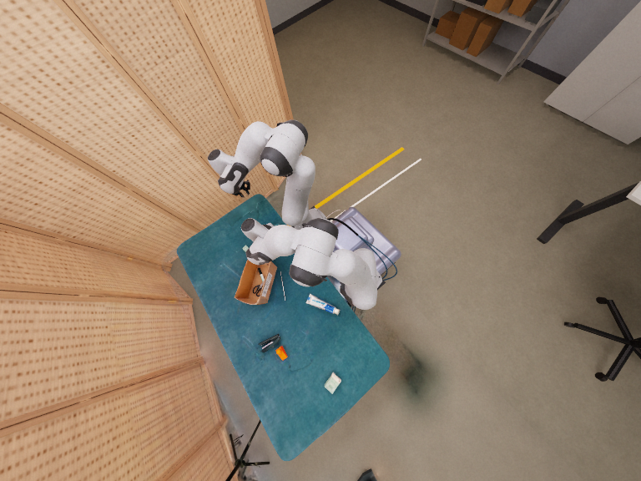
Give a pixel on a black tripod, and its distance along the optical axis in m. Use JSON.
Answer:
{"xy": [238, 462], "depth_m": 1.320}

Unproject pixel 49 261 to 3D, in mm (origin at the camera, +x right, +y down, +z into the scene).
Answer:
(-1507, 118, 1133)

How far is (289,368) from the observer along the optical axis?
108.9 centimetres

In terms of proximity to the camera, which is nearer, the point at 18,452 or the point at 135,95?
the point at 18,452

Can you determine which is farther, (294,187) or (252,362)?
(252,362)

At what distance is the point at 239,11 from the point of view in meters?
1.157

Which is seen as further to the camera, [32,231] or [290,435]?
[32,231]

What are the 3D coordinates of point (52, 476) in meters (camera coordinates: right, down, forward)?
(-1.034, 0.911, 0.787)

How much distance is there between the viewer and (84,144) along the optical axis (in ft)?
3.583

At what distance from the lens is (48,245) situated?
1217mm

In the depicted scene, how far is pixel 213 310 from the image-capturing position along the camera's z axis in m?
1.228

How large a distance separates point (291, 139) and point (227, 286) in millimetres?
984

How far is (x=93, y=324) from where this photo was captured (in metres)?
1.141

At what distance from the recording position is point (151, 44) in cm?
95.9

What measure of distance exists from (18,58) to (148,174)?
0.653 meters

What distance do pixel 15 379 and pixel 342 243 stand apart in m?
1.520

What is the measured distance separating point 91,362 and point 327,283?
4.259ft

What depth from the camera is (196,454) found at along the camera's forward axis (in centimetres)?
133.9

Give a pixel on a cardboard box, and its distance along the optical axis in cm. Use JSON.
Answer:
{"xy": [246, 286], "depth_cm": 119.8}
